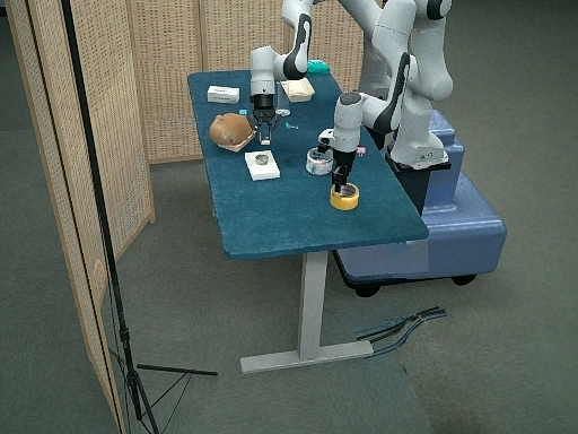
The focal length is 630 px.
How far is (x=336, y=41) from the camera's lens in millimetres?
3512

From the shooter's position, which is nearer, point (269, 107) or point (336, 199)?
point (336, 199)

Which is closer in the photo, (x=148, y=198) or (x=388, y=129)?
(x=388, y=129)

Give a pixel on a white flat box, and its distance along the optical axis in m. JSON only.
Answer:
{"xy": [274, 172], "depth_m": 2.344}

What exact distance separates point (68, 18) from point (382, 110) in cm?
98.2

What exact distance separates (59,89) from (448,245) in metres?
1.685

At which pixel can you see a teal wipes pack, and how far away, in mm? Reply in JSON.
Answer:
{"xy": [313, 68], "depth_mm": 3064}

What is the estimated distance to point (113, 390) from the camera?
6.960ft

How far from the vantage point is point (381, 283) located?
2.804m

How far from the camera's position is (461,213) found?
2.823 m

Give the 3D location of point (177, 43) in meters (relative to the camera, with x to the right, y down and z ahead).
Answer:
(-0.579, -0.903, 3.287)

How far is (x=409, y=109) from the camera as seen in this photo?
7.596 feet

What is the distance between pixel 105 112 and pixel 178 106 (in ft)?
2.962

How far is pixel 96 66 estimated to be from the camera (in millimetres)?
2497

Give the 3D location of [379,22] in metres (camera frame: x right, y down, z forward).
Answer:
(0.284, -0.608, 1.969)

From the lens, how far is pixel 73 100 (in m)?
2.356

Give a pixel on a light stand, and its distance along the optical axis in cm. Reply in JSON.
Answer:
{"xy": [97, 184], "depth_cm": 165.3}

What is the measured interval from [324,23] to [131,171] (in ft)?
4.424

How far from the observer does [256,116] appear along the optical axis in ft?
7.702
